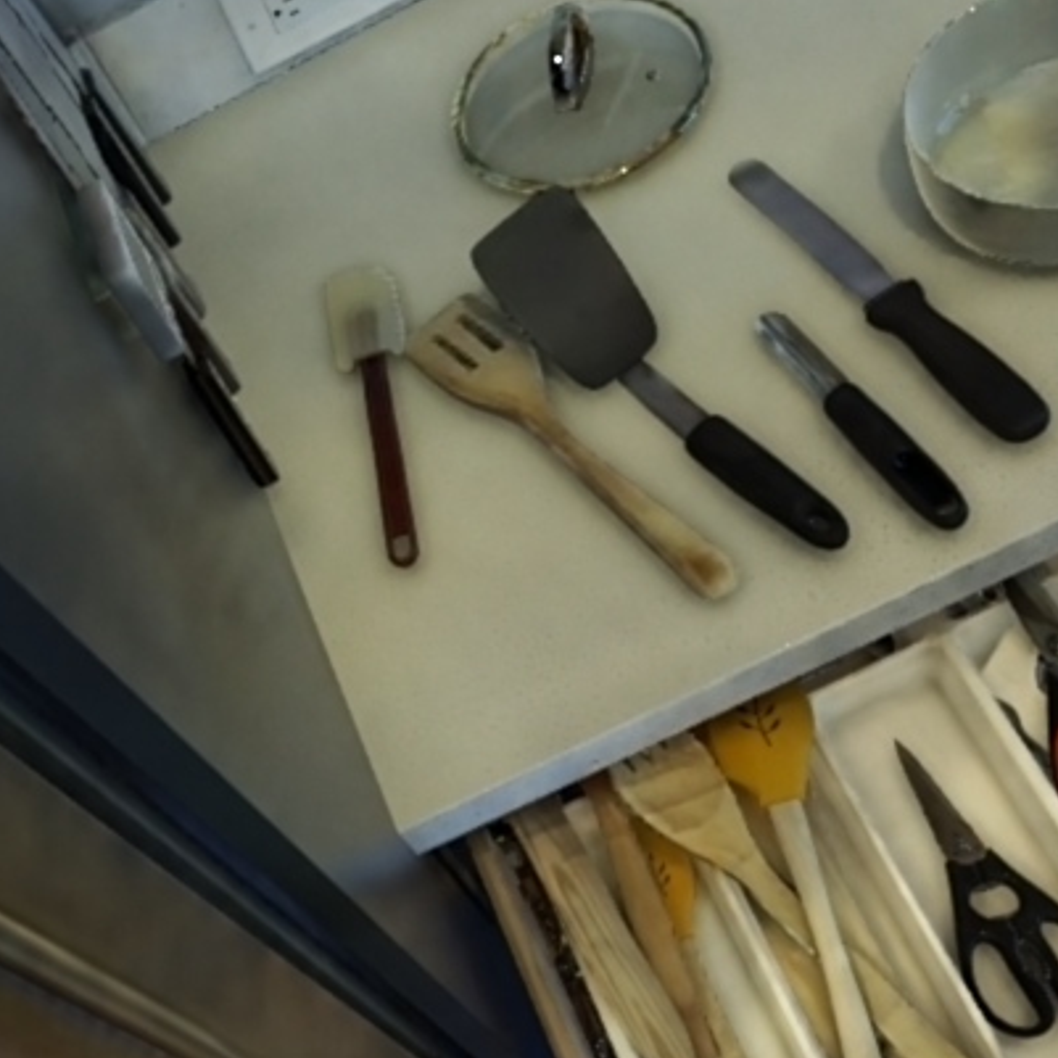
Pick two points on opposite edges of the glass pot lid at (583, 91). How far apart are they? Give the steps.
True size ≈ 18.1 cm
Edge pixels: (453, 135), (709, 50)
Apparent size = √((709 - 453)² + (135 - 50)²) = 270 px
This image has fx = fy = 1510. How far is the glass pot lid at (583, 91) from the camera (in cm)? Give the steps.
Depth = focal length · true size / apparent size = 1510 · 18.1 / 270 = 101.2 cm
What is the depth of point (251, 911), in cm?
59.3
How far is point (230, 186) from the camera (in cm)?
112.4
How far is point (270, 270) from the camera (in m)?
1.07
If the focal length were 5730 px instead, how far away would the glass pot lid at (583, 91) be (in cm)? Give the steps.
Depth = focal length · true size / apparent size = 5730 · 18.1 / 270 = 384.1 cm
